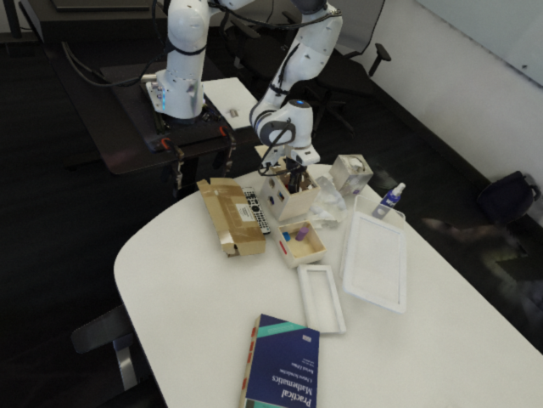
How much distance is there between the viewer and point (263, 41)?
2.693 meters

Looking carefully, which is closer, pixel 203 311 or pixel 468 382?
pixel 203 311

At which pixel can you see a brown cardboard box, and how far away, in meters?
(243, 224), 1.162 meters

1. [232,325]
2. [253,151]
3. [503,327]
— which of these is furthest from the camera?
[253,151]

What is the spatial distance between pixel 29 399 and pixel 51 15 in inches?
56.47

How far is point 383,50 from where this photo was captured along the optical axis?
8.972 feet

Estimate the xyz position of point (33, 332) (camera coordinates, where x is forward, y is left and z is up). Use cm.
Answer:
(151.4, 100.6, -54.4)

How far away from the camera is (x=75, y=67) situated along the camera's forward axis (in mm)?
1271

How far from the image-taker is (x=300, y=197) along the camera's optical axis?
48.45 inches

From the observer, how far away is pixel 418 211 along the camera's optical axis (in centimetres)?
275.3

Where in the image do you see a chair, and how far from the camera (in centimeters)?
(338, 70), 274.0 centimeters

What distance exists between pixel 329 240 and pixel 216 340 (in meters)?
0.546

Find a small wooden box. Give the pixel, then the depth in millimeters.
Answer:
(310, 252), 1241 millimeters

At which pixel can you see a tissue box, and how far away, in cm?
[354, 179], 140.4 cm

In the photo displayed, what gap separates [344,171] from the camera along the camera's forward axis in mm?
1403

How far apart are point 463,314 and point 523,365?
0.764 ft

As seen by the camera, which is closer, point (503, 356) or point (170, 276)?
point (170, 276)

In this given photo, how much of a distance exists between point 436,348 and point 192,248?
0.844 metres

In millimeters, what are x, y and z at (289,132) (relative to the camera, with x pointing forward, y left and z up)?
(1075, -55, 215)

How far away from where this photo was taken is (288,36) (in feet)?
8.918

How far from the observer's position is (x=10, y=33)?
1286mm

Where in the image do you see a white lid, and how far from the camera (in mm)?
[317, 307], 1102 mm
